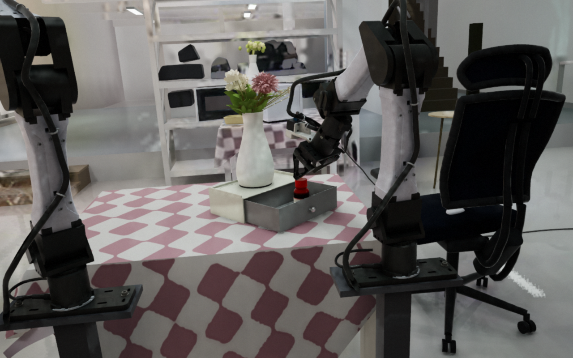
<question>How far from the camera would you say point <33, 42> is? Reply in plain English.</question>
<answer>The z-distance from the camera to point <33, 42> is 555 mm.</answer>
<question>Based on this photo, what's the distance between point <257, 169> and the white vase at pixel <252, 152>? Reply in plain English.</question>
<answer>distance from point <257, 169> to the white vase at pixel <252, 152> is roughly 47 mm</answer>
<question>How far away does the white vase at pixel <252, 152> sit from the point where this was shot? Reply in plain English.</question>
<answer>The z-distance from the camera to the white vase at pixel <252, 152> is 1180 mm.</answer>
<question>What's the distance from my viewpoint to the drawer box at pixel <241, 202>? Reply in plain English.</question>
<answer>In camera coordinates, the drawer box at pixel <241, 202> has a depth of 1126 mm.</answer>
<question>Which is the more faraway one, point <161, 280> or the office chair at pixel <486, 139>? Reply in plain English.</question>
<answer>Of point <161, 280> and the office chair at pixel <486, 139>, the camera is farther from the office chair at pixel <486, 139>.</answer>
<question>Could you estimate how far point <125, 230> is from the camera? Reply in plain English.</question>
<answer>In this image, the depth of point <125, 230> is roughly 1134 mm.</answer>
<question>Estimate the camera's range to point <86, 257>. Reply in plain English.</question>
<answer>Relative to the camera, point <86, 257> sits at a depth of 751 mm.</answer>
